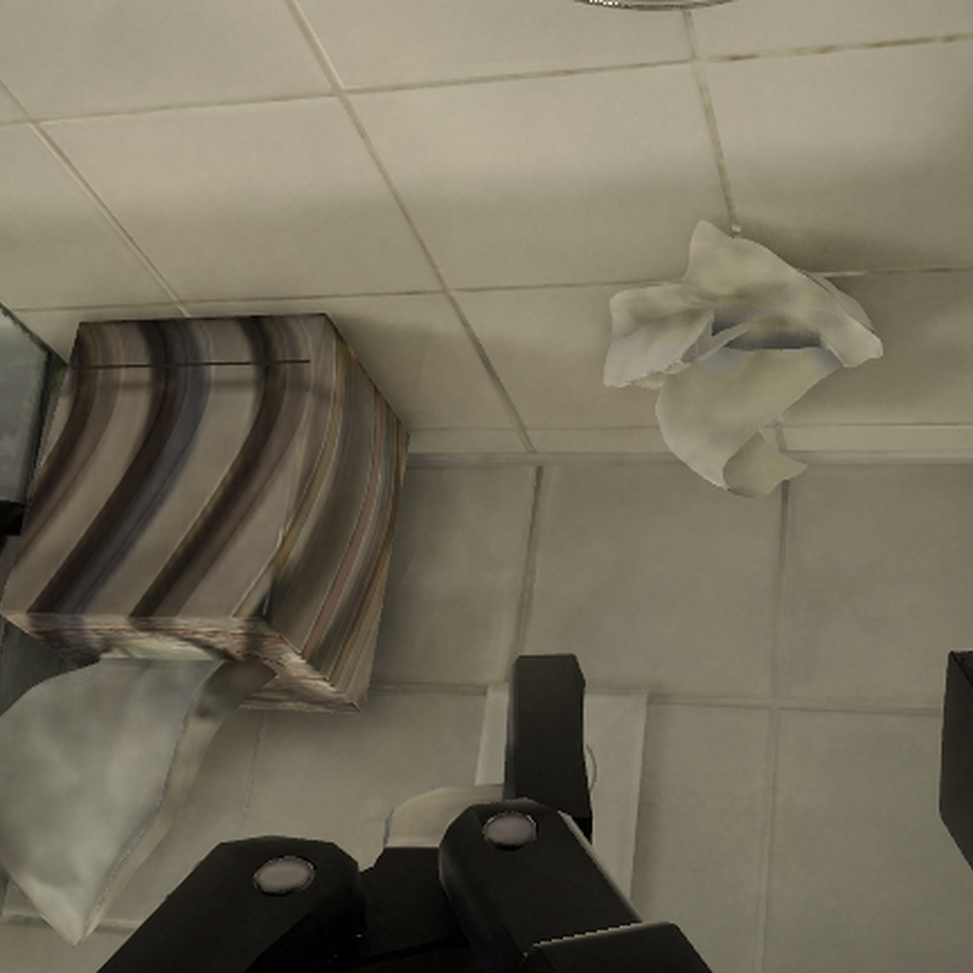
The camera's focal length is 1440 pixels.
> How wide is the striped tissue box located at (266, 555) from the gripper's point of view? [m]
0.147 m.
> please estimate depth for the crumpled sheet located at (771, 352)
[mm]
526 mm.
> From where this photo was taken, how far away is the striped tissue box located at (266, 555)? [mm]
522 mm.
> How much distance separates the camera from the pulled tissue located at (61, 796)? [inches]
22.1 in.
